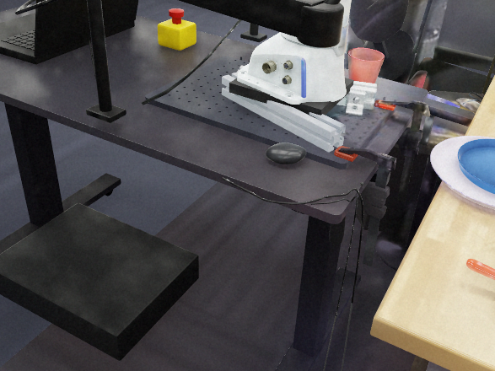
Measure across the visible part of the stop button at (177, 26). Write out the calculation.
True size ≈ 10.4 cm
Edge pixels: (177, 8), (177, 49)
Size in the image = 49 - 8 = 41 px
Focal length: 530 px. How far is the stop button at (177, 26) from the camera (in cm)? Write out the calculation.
Distance = focal length × true size / size in the image = 530 × 10.4 / 41 = 134.4 cm
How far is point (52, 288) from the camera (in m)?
1.465
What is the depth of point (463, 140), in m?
1.056
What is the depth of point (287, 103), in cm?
101.1
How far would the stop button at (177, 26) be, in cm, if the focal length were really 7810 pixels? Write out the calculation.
Distance = focal length × true size / size in the image = 7810 × 10.4 / 41 = 1981.1 cm
